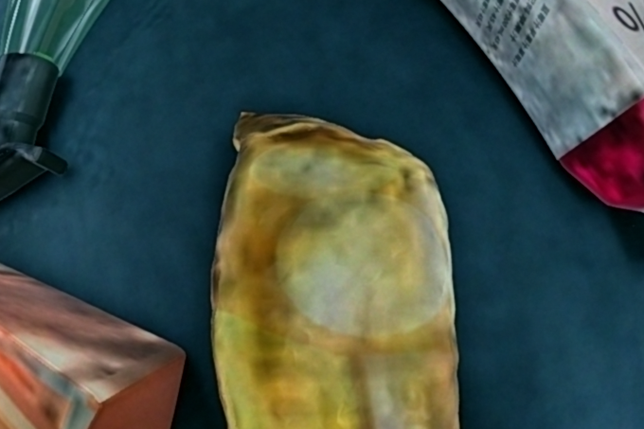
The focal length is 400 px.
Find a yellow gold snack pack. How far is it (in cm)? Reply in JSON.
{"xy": [317, 420], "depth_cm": 7.7}
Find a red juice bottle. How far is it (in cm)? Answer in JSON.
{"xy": [635, 45], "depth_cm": 6.4}
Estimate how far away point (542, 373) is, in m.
0.111
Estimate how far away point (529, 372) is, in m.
0.112
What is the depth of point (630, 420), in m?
0.109
